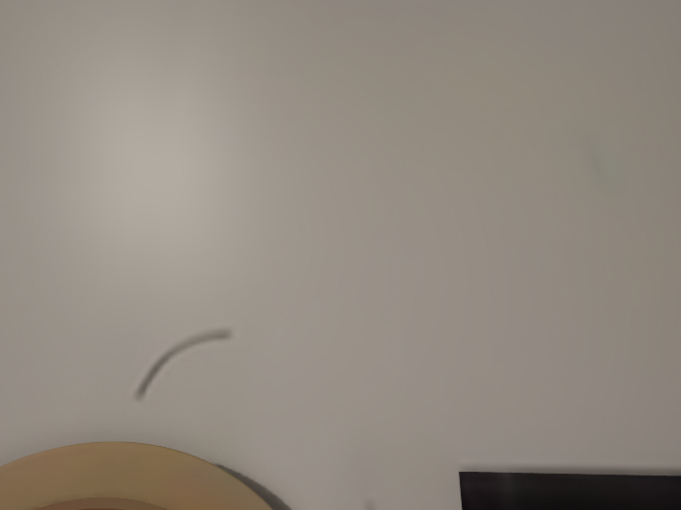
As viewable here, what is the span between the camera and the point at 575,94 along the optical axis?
0.34 meters

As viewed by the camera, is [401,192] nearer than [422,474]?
No

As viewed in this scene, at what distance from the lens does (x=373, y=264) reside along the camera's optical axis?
0.27 m

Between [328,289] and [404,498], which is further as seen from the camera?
[328,289]

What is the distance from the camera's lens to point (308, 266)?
270mm

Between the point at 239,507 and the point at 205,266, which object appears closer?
the point at 239,507

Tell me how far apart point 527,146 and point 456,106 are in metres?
0.04

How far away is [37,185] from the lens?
0.952 feet

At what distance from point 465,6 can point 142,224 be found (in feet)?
0.64

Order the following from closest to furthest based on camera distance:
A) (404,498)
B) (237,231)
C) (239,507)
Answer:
(239,507) < (404,498) < (237,231)

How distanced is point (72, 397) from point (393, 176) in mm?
140

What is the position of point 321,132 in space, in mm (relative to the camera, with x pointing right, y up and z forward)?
(-8, 49, 315)

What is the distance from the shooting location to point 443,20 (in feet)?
1.21

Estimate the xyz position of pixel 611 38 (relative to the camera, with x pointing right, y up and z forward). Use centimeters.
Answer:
(12.4, 9.9, 36.5)

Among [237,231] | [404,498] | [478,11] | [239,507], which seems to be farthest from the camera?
[478,11]

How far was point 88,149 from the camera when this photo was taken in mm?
304

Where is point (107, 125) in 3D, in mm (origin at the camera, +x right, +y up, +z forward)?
(-92, 51, 313)

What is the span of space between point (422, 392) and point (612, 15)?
0.23m

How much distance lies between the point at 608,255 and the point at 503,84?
98 mm

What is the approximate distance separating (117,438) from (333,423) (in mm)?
62

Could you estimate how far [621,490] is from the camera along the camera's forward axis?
0.729 ft

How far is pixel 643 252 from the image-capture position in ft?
0.92

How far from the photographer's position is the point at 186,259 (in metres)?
0.27
